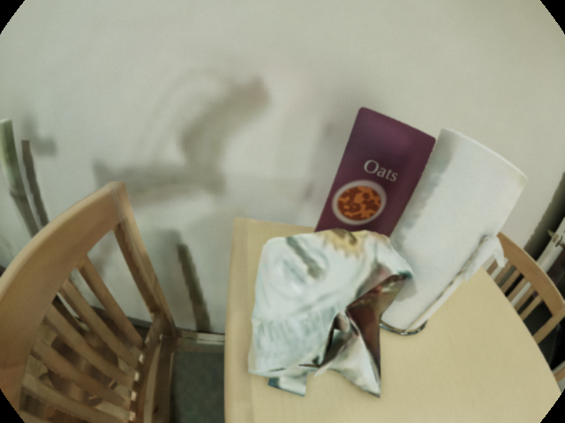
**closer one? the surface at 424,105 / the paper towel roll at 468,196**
The paper towel roll at 468,196

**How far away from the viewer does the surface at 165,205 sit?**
Approximately 517mm

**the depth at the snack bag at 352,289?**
Approximately 225mm

